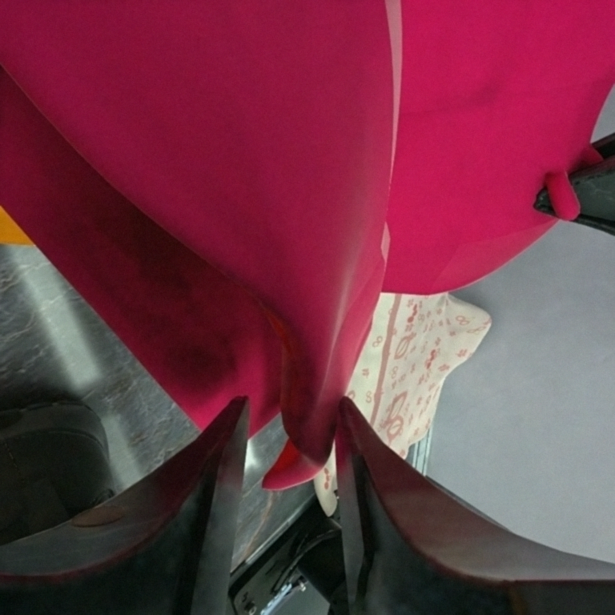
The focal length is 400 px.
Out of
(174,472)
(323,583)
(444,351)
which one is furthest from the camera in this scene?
(444,351)

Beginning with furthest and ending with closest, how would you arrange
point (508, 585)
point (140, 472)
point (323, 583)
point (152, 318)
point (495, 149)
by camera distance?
point (323, 583)
point (140, 472)
point (495, 149)
point (152, 318)
point (508, 585)

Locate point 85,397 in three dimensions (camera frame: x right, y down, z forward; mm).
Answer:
(-120, 49, 213)

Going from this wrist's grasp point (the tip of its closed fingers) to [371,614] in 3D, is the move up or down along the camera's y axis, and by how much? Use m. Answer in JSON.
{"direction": "down", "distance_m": 0.039}

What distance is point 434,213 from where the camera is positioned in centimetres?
19.3

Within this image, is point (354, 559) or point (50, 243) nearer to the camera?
point (50, 243)

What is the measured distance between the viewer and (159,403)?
0.25 metres

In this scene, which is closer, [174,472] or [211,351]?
[174,472]

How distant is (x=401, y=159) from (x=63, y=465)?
18.7 cm

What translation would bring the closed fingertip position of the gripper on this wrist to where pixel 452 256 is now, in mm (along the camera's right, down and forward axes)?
(83, -56, 80)

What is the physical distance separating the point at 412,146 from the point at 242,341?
4.18 inches

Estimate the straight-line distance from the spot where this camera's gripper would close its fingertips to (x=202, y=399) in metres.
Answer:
0.03

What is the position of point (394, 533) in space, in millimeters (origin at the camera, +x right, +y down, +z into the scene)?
(14, 35, 62)

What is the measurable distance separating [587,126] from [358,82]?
0.557 feet

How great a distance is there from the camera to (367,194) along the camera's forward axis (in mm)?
79

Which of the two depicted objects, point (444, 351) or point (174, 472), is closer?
point (174, 472)

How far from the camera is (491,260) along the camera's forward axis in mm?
236

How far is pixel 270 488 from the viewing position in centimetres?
17.8

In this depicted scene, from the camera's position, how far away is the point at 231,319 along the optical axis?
0.13m

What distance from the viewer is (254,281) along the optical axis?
0.04 meters

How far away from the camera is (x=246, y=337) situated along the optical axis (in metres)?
0.14

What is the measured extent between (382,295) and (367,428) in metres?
0.27

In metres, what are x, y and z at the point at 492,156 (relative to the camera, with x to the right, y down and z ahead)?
(0.083, -0.067, 0.176)

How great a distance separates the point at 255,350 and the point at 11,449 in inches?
3.97

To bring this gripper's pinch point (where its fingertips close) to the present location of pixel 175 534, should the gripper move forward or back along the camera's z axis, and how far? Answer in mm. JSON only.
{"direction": "back", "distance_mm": 70}

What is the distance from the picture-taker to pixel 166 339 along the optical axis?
0.365 feet

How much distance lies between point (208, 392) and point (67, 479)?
0.07 m
